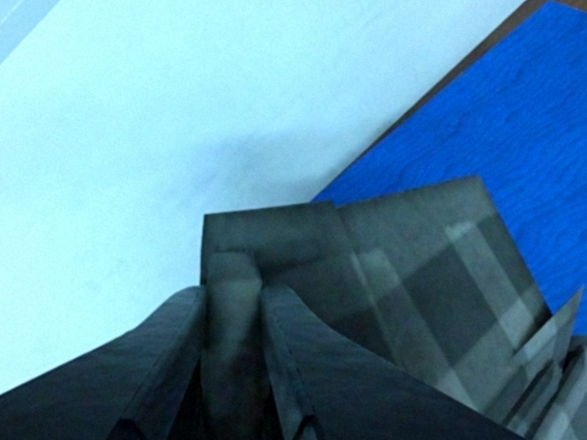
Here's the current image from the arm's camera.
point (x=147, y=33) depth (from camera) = 36.1 cm
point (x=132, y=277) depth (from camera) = 50.1 cm
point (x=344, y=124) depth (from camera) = 54.3 cm
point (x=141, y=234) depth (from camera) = 47.4 cm
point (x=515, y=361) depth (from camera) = 13.7 cm
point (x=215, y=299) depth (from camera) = 8.7 cm
